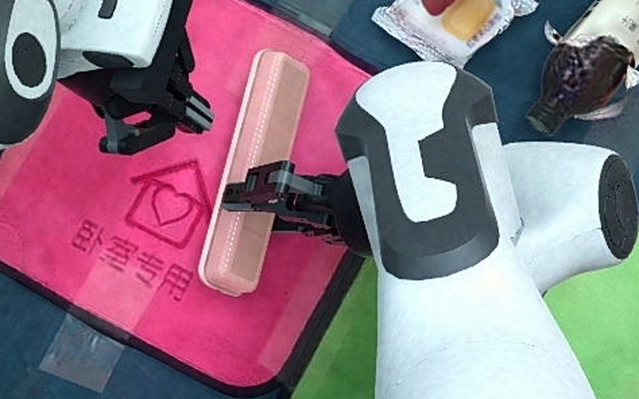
Can you tell how far the pale pink pencil case at (268,90) is from the camera, in m? Tell me briefly.
Answer:
Looks like 1.20 m.
Which is nearest the camera out of the surface at (308,179) and the surface at (4,30)? Tell me briefly.
Answer:
The surface at (4,30), it seems.
Need the farther of the surface at (514,396) and the surface at (224,76) from the camera. Answer in a sentence.
Answer:
It would be the surface at (224,76).
Tell me how far into the scene the white packaged snack at (456,2) sits, measured from the camera. Answer in m. Answer in a sentence.
Answer:
It's roughly 1.26 m from the lens.
Distance of the surface at (20,278) from the lens, in m? Answer in a sentence.
Answer:
I'd say 1.20 m.
How far does the surface at (636,382) lie from the point of view of this shot, in m? Tell me briefly.
Answer:
Roughly 1.21 m from the viewpoint.
Tell me if the surface at (46,205) is beyond 0.6 m from the camera.
Answer:
yes
